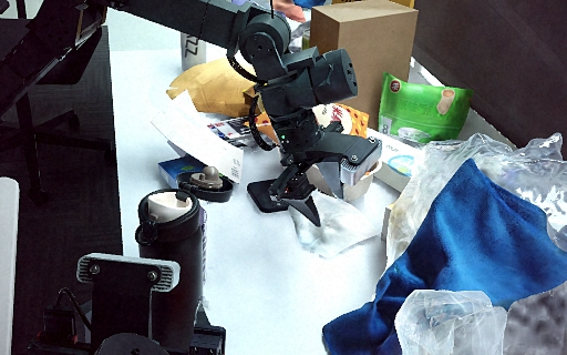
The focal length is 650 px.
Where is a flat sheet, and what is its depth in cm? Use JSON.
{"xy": [199, 139], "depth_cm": 109.6}
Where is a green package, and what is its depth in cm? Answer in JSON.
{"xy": [409, 118], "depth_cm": 118.8}
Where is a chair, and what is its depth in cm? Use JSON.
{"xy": [43, 127], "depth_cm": 251.5}
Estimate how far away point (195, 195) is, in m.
0.671
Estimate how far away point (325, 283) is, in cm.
87.7
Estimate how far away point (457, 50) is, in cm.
134.3
